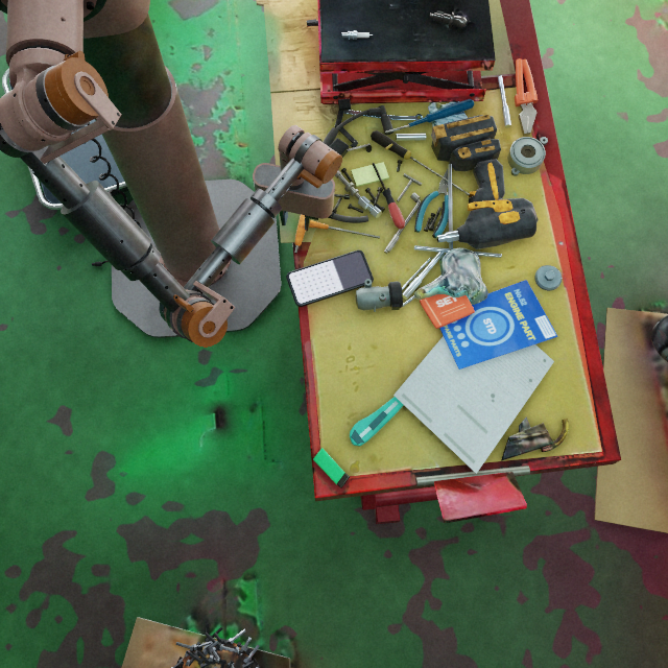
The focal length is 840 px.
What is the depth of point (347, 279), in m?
1.700
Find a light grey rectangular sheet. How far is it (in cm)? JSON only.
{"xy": [435, 400], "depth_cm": 161.0}
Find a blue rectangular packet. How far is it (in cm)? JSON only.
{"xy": [491, 331], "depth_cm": 166.3}
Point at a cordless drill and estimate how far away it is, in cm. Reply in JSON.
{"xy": [491, 213], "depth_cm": 169.4}
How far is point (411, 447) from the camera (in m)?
1.600
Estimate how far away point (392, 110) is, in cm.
183.6
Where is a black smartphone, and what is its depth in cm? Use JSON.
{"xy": [316, 281], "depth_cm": 169.9}
